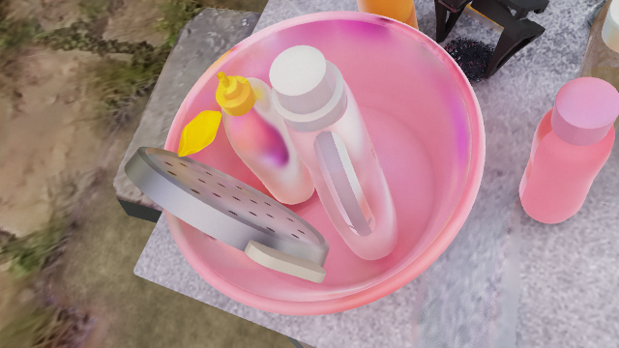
<question>Is distance camera to the perforated metal lid at 230,198 smaller than 31 centimeters?</question>
<answer>No</answer>
<question>is pixel 465,47 more distant from the lens than the pink laundry detergent bottle at 343,160</question>
<answer>Yes</answer>
<question>I want to know how far pixel 161,197 is from the camera. Tell me briefly.</question>
<answer>Looks like 38.4 centimeters.</answer>
<question>Distance of pixel 366,49 from the lens? Tell me briefly.</question>
<answer>About 62.9 centimeters.</answer>
<question>Give me the range from the camera to pixel 191,197. Tell me briefly.</question>
<answer>37.9 centimeters.</answer>
<question>Tell me the distance from the viewpoint to pixel 485,7. Tell me briefly.</question>
<answer>Somewhere near 59.6 centimeters.</answer>
